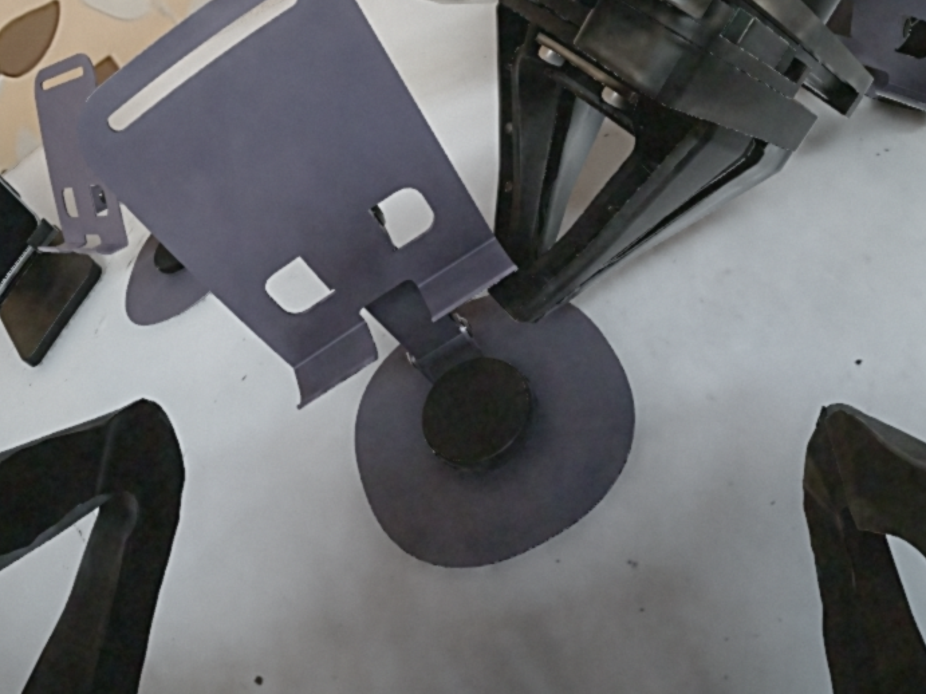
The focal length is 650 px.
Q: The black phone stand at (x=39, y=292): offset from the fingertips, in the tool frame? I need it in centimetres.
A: 28.6 cm to the left; 8.3 cm down; 20.9 cm forward.
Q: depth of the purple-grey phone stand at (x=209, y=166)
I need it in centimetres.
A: 11.2 cm.
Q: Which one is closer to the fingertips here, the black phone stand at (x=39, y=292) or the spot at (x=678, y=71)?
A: The spot at (x=678, y=71).
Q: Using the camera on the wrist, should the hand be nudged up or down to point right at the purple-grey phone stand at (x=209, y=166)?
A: Up.
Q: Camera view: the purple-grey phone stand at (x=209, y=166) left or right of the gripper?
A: Left.
